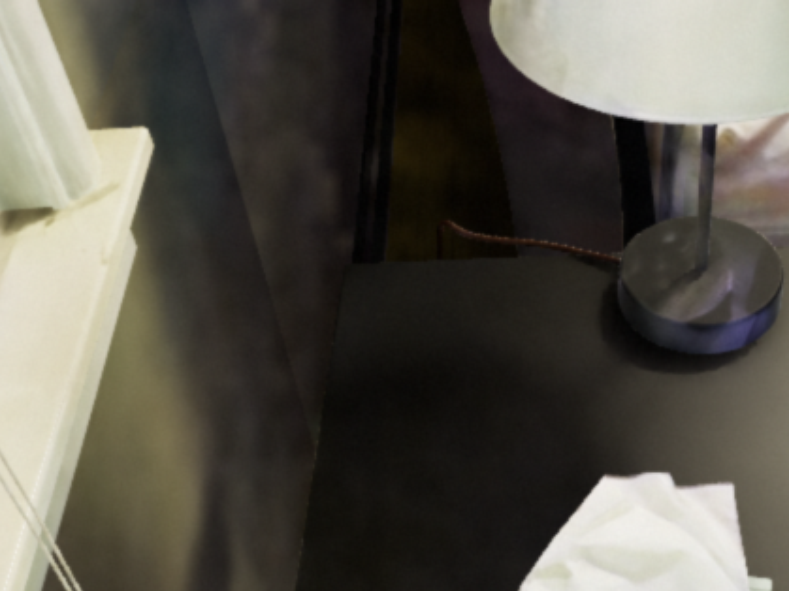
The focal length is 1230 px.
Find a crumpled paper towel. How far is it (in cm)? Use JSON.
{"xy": [648, 558], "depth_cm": 58.2}
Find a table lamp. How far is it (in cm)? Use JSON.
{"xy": [684, 81], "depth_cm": 64.0}
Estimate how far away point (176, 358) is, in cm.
91.8
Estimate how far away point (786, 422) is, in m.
0.82
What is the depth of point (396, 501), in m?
0.78
